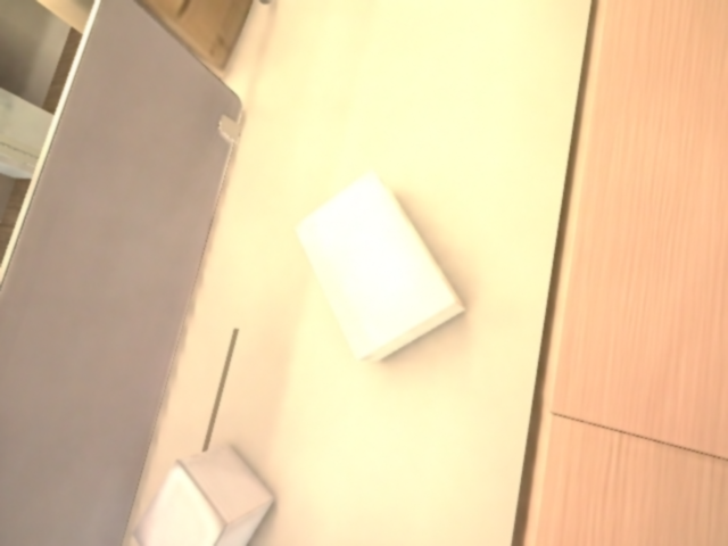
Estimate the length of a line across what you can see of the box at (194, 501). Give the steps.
Physical span ≈ 16.8 cm
Endpoints: (162, 482), (251, 535)
Apparent span = √((251 − 162)² + (535 − 482)²) = 104 px
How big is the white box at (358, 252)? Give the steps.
Physical span ≈ 25.3 cm
Endpoints: (327, 202), (413, 338)
Apparent span = √((413 − 327)² + (338 − 202)²) = 161 px
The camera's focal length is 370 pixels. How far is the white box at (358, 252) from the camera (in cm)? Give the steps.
Distance from the camera = focal length × physical span ÷ apparent span = 370 × 25.3 ÷ 161 = 58.1 cm
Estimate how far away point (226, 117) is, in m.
0.791
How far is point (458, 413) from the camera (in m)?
0.529
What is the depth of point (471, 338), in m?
0.544
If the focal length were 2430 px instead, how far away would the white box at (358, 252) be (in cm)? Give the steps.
Distance from the camera = focal length × physical span ÷ apparent span = 2430 × 25.3 ÷ 161 = 381.9 cm
